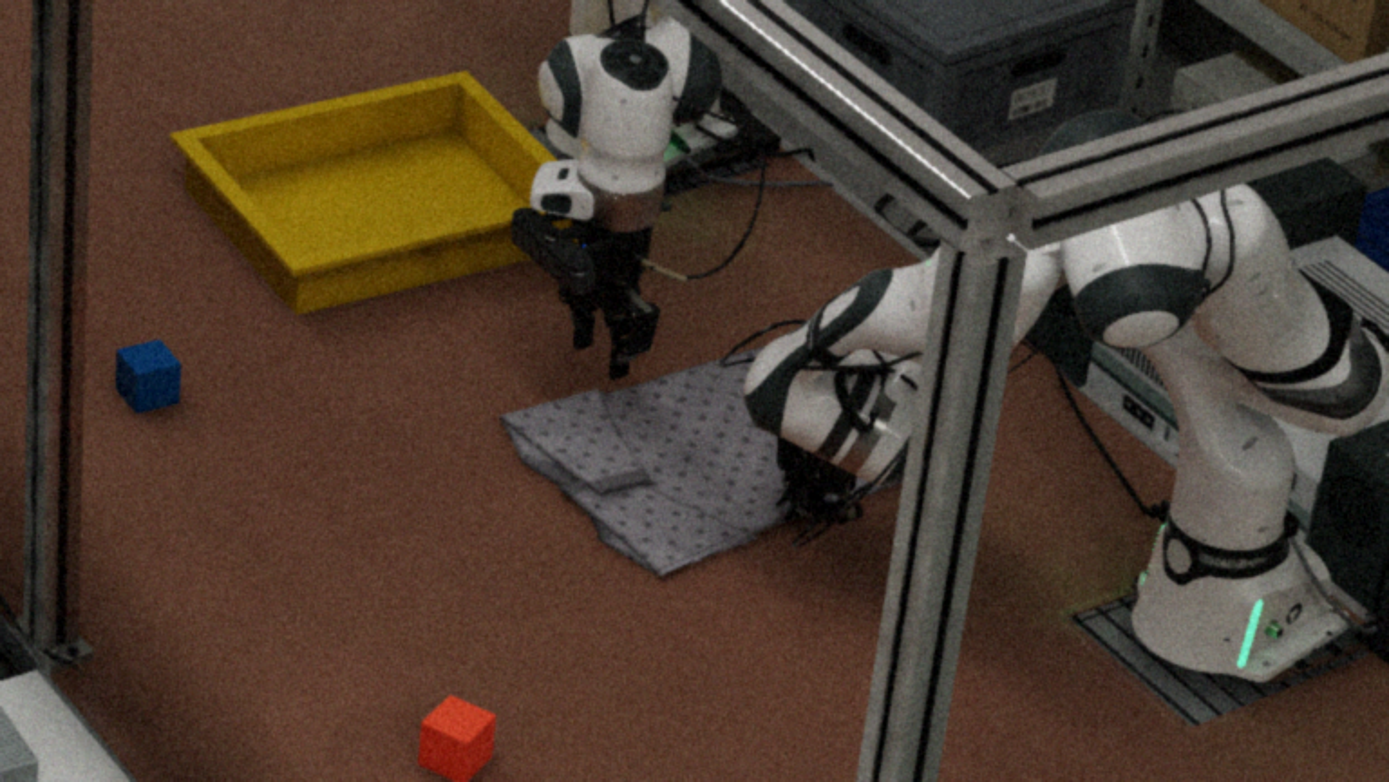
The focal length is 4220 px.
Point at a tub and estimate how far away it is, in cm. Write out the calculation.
Pixel: (364, 190)
Opposite edges: (217, 227), (553, 156)
Span in the image = sqrt((553 - 217)**2 + (227 - 156)**2) = 343 px
Real span ~ 38.4 cm
Distance from the camera = focal length * real span / span in the image = 4220 * 38.4 / 343 = 472.4 cm
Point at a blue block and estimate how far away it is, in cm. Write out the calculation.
Pixel: (154, 386)
Opposite edges: (140, 344), (155, 409)
Span in the image = sqrt((155 - 140)**2 + (409 - 344)**2) = 67 px
Real span ~ 6.9 cm
Distance from the camera = focal length * real span / span in the image = 4220 * 6.9 / 67 = 434.6 cm
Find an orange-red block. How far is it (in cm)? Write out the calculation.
Pixel: (453, 724)
Opposite edges: (441, 774), (472, 704)
Span in the image = sqrt((472 - 441)**2 + (774 - 704)**2) = 77 px
Real span ~ 7.1 cm
Distance from the camera = focal length * real span / span in the image = 4220 * 7.1 / 77 = 389.1 cm
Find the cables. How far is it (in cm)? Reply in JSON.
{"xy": [1060, 377], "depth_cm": 455.6}
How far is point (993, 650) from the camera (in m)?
4.161
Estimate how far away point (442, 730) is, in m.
3.889
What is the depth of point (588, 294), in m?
4.320
